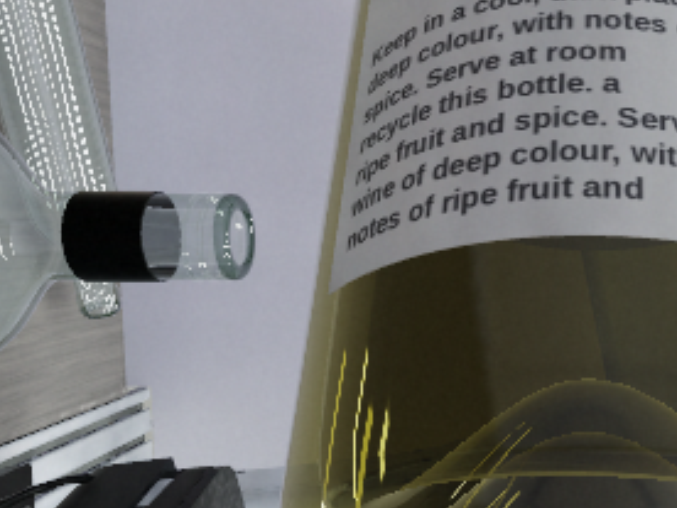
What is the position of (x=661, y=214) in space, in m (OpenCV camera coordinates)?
(0.030, -0.004, 0.079)

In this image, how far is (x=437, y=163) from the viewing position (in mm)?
91

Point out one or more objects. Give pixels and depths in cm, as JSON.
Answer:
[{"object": "green wine bottle", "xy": [499, 342], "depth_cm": 7.7}]

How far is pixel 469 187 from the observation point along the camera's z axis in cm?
8.7

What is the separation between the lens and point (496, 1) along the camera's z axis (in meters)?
0.10

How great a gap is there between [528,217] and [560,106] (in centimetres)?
1.3

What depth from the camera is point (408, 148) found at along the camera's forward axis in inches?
3.75

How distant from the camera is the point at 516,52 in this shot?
92mm

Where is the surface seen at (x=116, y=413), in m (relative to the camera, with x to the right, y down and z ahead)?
(-0.181, 0.140, 0.825)

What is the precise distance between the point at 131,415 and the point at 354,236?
776 mm

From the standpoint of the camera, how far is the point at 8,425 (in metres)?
0.68

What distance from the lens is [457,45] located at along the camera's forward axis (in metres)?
0.10

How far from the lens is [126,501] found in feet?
1.65
